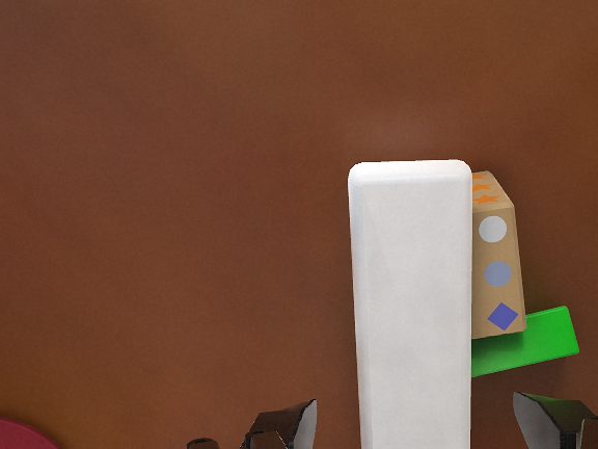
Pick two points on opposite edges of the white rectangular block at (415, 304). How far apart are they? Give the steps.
Actual size ≈ 4.2 cm
Opposite edges: (354, 304), (471, 304)
Size in the image = 471 − 354 = 117 px
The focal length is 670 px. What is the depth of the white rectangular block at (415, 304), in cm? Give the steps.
Distance = focal length × actual size / size in the image = 670 × 4.2 / 117 = 24.1 cm
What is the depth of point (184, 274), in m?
0.301
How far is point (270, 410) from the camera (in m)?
0.323
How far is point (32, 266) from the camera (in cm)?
29.8
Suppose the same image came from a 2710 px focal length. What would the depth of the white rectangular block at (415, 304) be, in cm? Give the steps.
Distance = focal length × actual size / size in the image = 2710 × 4.2 / 117 = 97.3 cm
